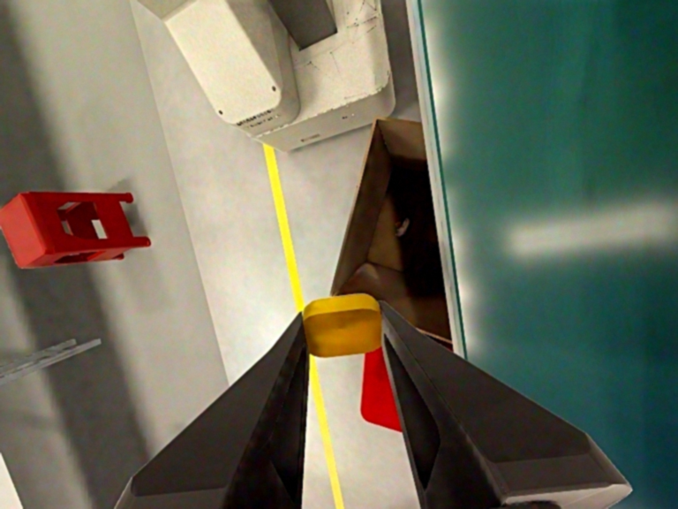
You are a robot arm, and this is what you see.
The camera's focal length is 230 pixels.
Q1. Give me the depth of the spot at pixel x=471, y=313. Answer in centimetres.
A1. 14.0 centimetres, roughly.

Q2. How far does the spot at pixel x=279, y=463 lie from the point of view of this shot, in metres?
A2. Estimated at 0.078 metres.

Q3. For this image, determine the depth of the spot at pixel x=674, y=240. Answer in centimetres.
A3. I'd estimate 10.8 centimetres.

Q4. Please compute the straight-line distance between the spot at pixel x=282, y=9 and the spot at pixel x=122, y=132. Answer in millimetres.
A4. They're about 1294 millimetres apart.

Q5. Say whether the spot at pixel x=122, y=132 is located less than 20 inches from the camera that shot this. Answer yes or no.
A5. No.

